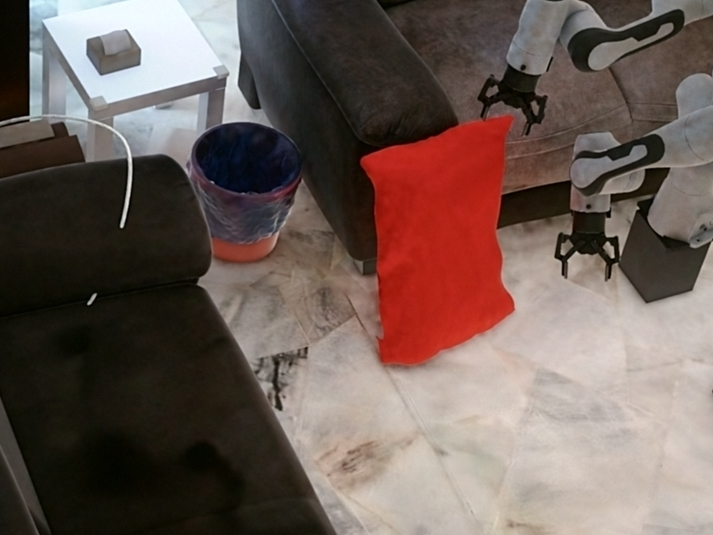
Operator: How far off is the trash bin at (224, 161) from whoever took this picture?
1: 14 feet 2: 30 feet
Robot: 1
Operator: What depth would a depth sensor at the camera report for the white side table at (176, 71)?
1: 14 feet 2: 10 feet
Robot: 1
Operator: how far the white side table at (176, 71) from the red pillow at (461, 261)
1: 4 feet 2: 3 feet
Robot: 2
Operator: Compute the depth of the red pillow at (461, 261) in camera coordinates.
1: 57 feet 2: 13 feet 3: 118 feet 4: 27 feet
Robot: 2
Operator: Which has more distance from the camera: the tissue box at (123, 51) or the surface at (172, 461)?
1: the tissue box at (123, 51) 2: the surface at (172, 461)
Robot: 1
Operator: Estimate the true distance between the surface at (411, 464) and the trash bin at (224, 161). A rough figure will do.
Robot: 3 feet
